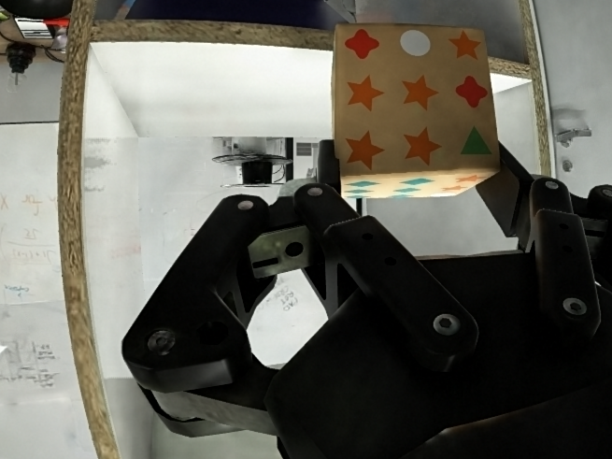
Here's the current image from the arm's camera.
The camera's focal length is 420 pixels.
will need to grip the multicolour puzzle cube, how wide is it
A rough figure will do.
6 centimeters

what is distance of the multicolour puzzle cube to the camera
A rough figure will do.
14 centimeters

